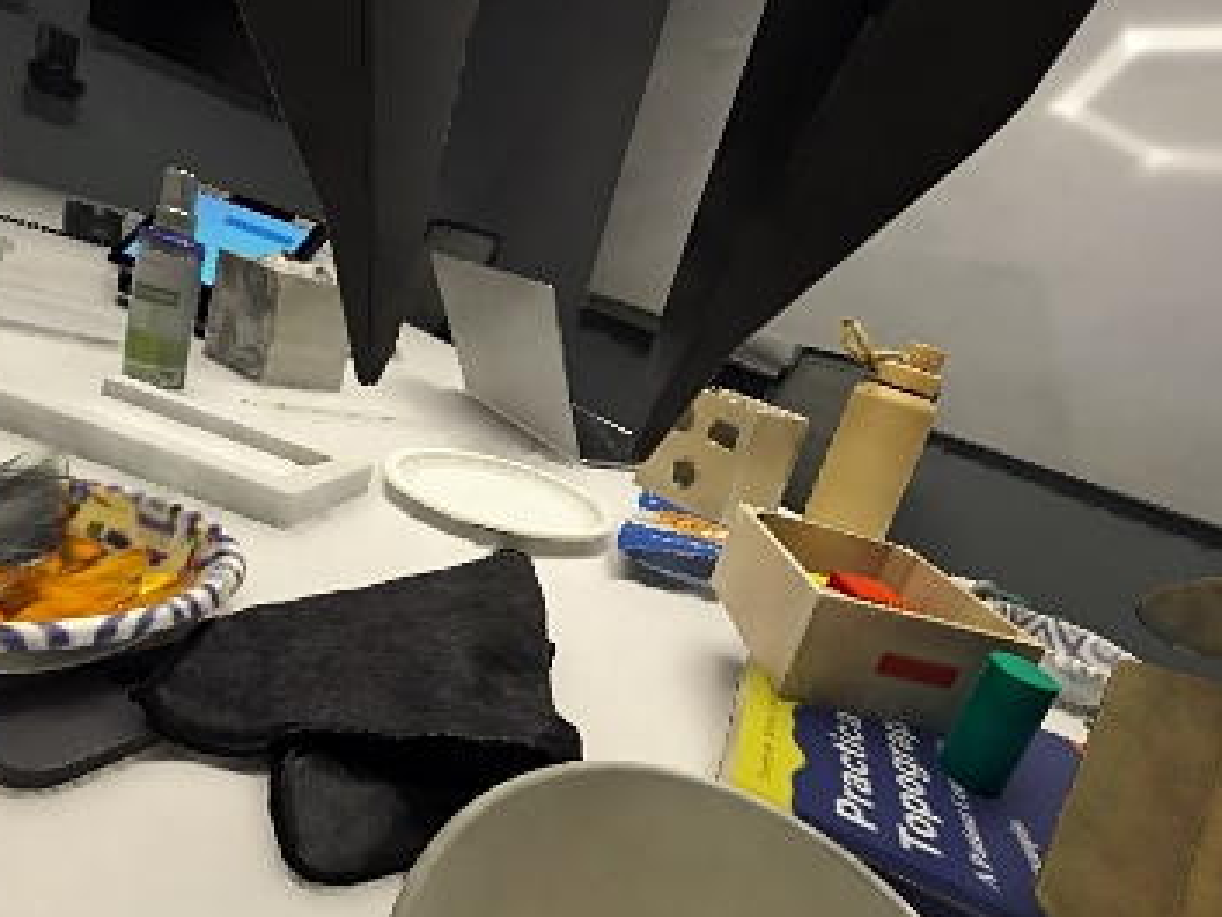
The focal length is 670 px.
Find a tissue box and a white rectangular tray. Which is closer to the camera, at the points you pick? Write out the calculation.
Tissue box: pixel (275, 335), depth: about 73.3 cm
White rectangular tray: pixel (286, 463), depth: about 51.6 cm
Depths: 51.6 < 73.3
Closer to the camera: white rectangular tray
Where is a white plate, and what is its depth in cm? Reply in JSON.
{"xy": [508, 498], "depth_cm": 63.1}
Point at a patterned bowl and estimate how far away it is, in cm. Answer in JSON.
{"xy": [185, 547], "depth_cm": 32.8}
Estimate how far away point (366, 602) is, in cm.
31.9
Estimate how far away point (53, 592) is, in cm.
28.6
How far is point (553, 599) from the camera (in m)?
0.459
